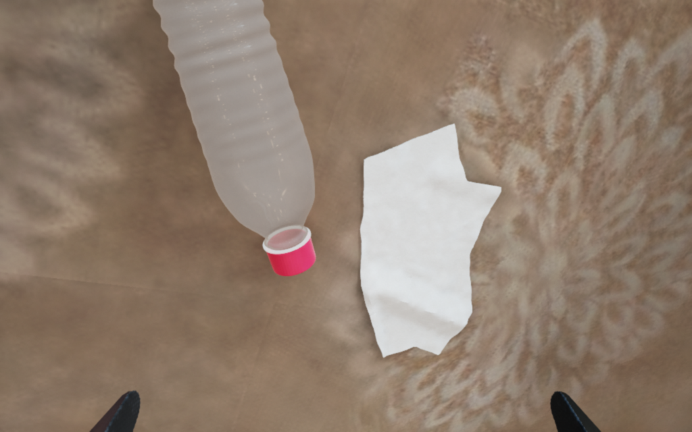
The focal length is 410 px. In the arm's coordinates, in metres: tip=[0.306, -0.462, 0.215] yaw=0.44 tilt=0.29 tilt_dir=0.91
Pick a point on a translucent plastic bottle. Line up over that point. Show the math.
Translucent plastic bottle: pixel (265, 197)
Where the gripper would land: (282, 177)
Error right in the picture ≈ -0.010 m
Error up in the picture ≈ -0.011 m
Picture right, in the arm's axes = (cos(yaw), sin(yaw)) = (cos(0.44), sin(0.44)) = (0.905, 0.426)
Picture up, in the arm's axes = (-sin(yaw), cos(yaw)) = (-0.426, 0.905)
Move = error right × picture right + error up × picture up = -0.010 × (0.905, 0.426) + (-0.011) × (-0.426, 0.905) = (-0.004, -0.014) m
New position = tip + move = (0.306, -0.462) + (-0.004, -0.014) = (0.302, -0.476) m
Length of the move = √((-0.004)² + (-0.014)²) = 0.015 m
Lined up before the move (within 0.02 m)? 0.015 < 0.02, so yes
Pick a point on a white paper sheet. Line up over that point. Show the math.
White paper sheet: pixel (426, 203)
Where the gripper would land: (282, 177)
Error right in the picture ≈ 0.117 m
Error up in the picture ≈ -0.056 m
Picture right, in the arm's axes = (cos(yaw), sin(yaw)) = (cos(0.44), sin(0.44)) = (0.905, 0.426)
Picture up, in the arm's axes = (-sin(yaw), cos(yaw)) = (-0.426, 0.905)
Move = error right × picture right + error up × picture up = 0.117 × (0.905, 0.426) + (-0.056) × (-0.426, 0.905) = (0.130, -0.001) m
New position = tip + move = (0.306, -0.462) + (0.130, -0.001) = (0.436, -0.463) m
Length of the move = √(0.130² + (-0.001)²) = 0.130 m
Lined up before the move (within 0.02 m)? 0.130 ≥ 0.02, so no
